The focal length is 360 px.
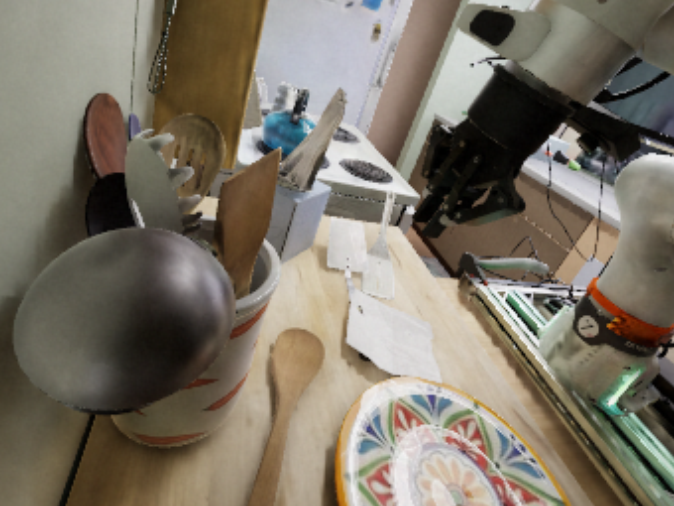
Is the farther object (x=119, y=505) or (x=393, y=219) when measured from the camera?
(x=393, y=219)

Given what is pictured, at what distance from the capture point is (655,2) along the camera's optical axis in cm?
22.6

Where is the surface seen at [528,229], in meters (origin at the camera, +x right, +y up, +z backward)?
(1.095, 0.155, -2.066)

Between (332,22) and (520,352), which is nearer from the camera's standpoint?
(520,352)

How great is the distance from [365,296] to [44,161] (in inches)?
20.13

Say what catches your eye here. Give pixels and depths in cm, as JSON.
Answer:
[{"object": "white flat sheet", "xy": [399, 336], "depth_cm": 58.5}, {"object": "kitchen utensil", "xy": [167, 213], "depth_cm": 20.3}, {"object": "wooden spoon", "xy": [290, 348], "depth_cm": 49.6}, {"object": "wooden turner", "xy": [238, 229], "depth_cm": 23.1}, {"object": "soup ladle", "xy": [125, 318], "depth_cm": 13.8}]

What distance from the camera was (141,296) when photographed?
0.465ft

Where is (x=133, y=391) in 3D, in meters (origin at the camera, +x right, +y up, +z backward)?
(-0.076, -0.050, -0.143)

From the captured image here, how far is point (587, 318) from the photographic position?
0.608 m

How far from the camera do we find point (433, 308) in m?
0.679

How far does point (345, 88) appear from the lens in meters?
1.681

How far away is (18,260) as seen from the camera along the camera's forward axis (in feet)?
0.517

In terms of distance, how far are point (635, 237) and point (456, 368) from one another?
0.336 m

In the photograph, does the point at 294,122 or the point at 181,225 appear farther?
the point at 294,122

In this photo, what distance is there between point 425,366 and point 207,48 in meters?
0.488

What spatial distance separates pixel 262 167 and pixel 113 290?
0.106m

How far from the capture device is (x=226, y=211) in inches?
8.02

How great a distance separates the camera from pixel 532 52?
0.257 meters
